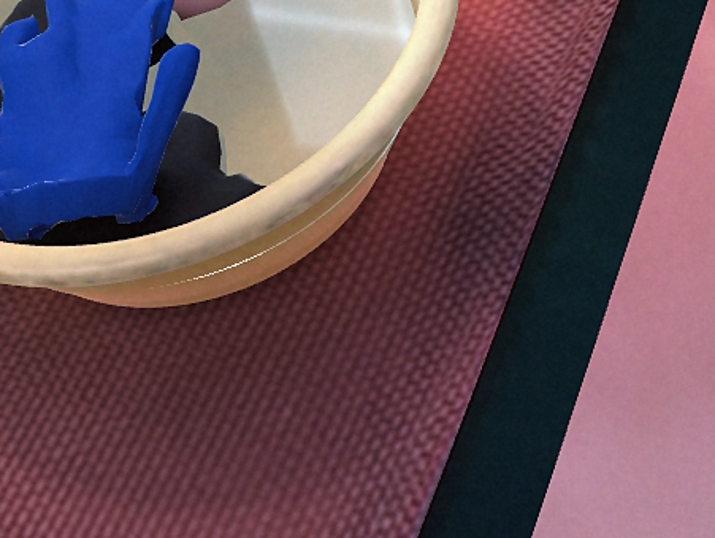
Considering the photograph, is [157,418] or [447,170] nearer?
[157,418]

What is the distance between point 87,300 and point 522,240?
265mm

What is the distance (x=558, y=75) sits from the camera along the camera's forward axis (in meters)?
0.887

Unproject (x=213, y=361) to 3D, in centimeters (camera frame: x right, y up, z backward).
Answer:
(-8.2, -5.2, -83.5)

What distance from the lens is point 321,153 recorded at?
743 millimetres

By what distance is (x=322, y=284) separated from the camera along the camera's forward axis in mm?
850

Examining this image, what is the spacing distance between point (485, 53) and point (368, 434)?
0.280m

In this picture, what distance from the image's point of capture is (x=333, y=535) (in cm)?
75.0

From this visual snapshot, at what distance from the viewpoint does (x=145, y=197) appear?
798 mm

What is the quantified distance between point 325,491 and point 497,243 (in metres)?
0.170

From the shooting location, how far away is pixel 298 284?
2.799 ft

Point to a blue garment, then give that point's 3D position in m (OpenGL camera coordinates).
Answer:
(78, 110), at (-0.159, 0.090, -0.827)

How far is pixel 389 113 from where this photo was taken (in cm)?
75.1

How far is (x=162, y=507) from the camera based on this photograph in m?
0.786

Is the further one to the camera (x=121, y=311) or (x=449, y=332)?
(x=121, y=311)

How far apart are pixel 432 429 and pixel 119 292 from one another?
187mm

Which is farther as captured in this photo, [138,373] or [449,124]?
[449,124]

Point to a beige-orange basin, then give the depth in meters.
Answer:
[367, 19], 0.880 meters

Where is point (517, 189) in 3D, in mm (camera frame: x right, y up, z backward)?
(92, 46, -842)
